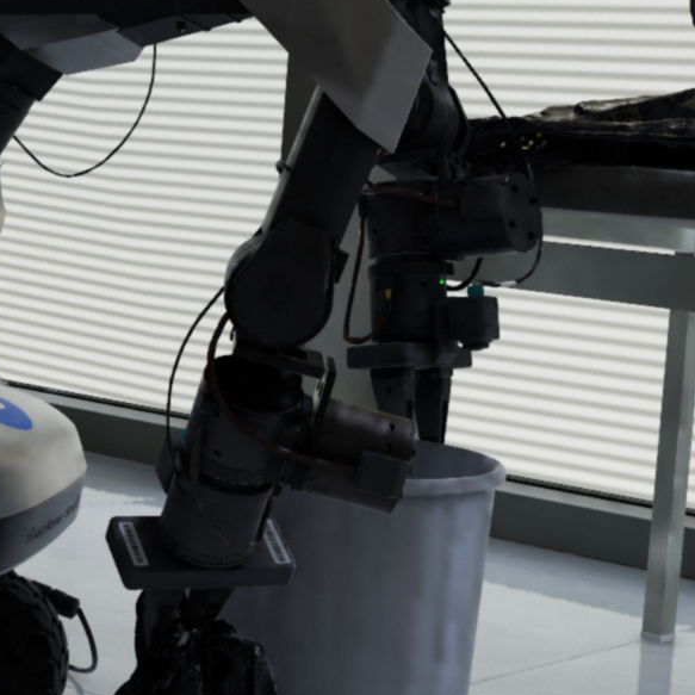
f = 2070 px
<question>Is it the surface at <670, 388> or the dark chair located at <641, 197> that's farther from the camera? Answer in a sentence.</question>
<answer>Of the surface at <670, 388> and the dark chair located at <641, 197>, the one sitting further away is the surface at <670, 388>.</answer>
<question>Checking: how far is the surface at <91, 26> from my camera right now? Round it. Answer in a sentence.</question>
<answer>From the viewpoint of this photo, the surface at <91, 26> is 1.7 m away.</answer>
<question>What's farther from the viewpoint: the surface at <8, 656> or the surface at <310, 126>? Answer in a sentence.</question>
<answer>Between the surface at <8, 656> and the surface at <310, 126>, the greater distance from the camera belongs to the surface at <8, 656>.</answer>
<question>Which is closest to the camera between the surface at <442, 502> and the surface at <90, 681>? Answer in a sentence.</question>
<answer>Depth-wise, of the surface at <442, 502> and the surface at <90, 681>, the nearer is the surface at <442, 502>.</answer>
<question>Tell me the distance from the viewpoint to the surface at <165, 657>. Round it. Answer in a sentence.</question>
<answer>The camera depth at the surface at <165, 657> is 1.2 m.</answer>
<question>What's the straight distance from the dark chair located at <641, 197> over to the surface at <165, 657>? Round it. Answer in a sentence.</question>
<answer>The segment joining the dark chair located at <641, 197> and the surface at <165, 657> has a length of 0.5 m.</answer>
